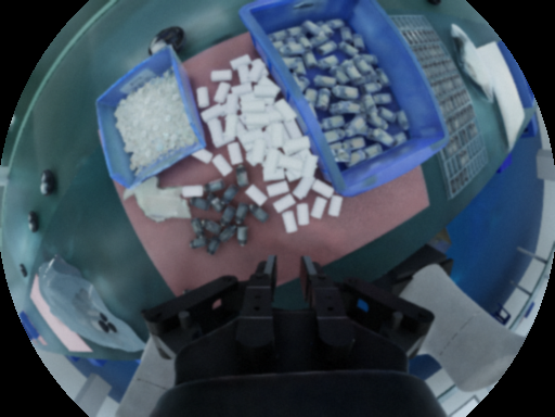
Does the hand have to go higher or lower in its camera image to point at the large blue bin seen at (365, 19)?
Up, in the image.

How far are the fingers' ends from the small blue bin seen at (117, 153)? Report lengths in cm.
The gap is 23.8cm.

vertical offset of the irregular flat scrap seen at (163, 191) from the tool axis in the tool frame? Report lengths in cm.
Estimate: 6.1cm up.

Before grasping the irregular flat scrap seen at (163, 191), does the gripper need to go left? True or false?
true

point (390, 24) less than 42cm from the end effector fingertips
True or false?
true

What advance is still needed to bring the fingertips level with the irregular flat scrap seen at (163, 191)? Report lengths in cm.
Something like 8.2cm.

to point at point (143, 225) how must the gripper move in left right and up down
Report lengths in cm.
Slide 21.1cm to the left and 1.3cm up.

